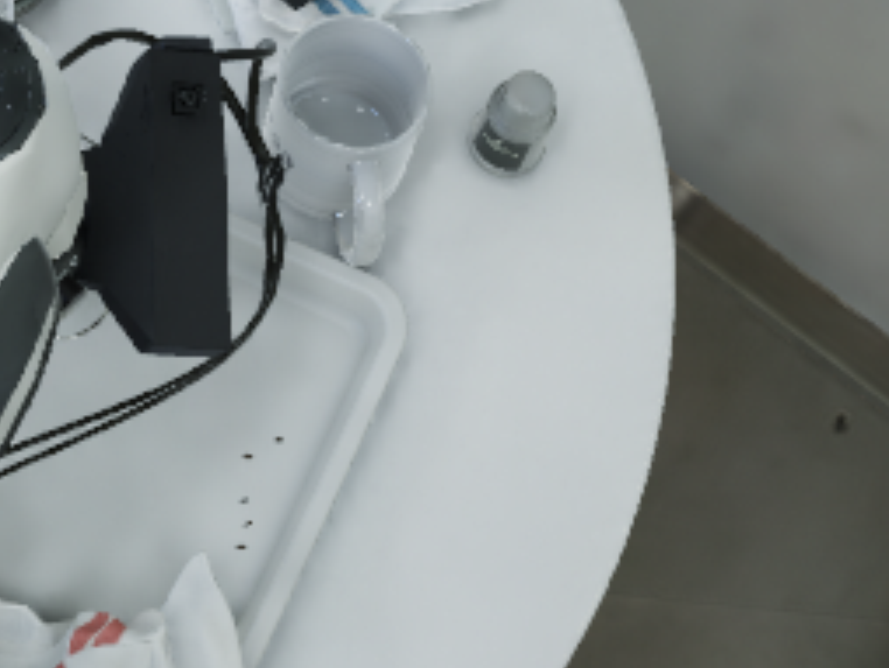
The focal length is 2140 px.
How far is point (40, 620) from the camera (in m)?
1.052
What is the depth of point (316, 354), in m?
1.145
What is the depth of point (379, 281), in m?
1.143
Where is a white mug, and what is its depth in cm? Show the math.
Position in the image: (341, 152)
Opposite edges: (269, 107), (408, 156)
Apparent span = sqrt((408 - 269)^2 + (156 - 107)^2) = 147 px
Real span: about 7.7 cm
Depth = focal length * real span / apparent span = 2140 * 7.7 / 147 = 112.1 cm
